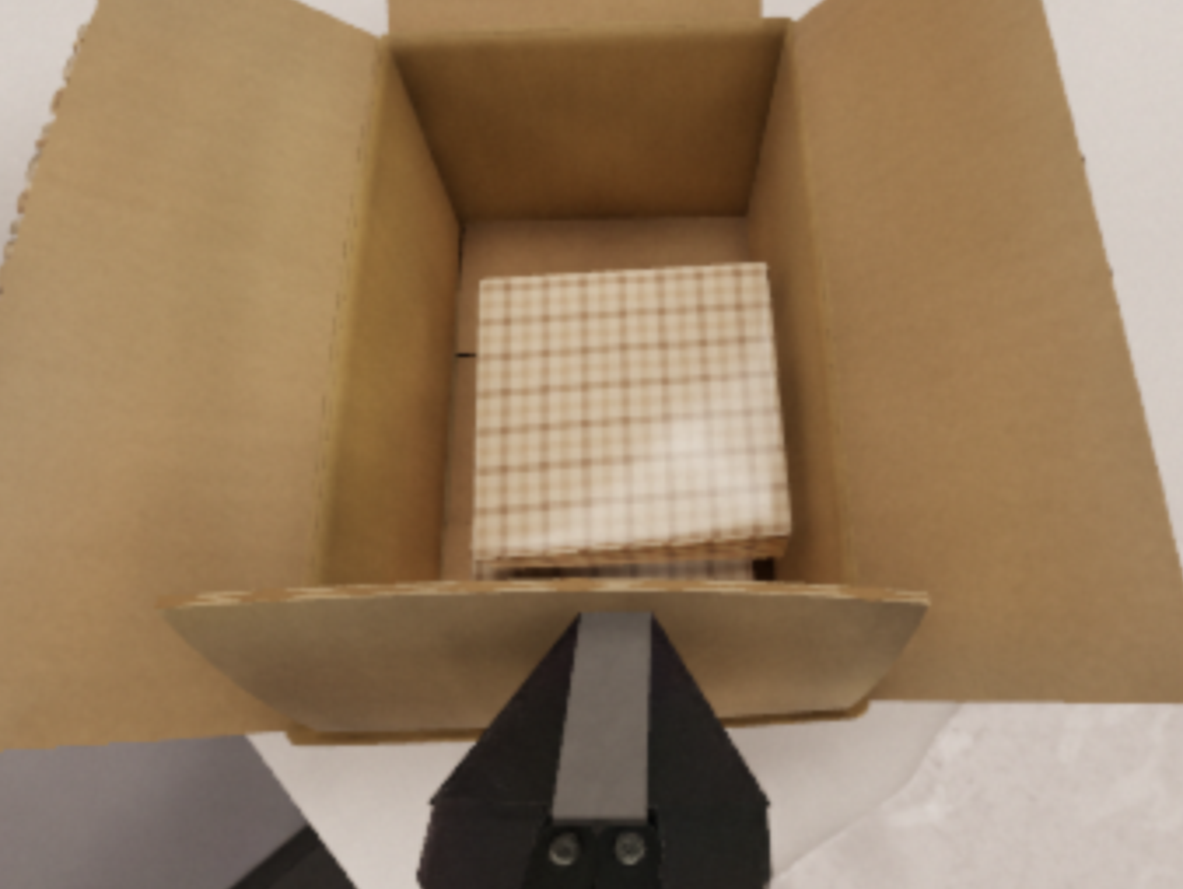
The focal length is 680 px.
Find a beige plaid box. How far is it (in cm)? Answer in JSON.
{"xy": [621, 404], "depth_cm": 22.9}
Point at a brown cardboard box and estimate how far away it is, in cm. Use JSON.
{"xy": [99, 491], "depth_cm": 15.3}
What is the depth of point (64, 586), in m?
0.146
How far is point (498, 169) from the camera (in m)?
0.284
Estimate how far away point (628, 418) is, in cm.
22.7
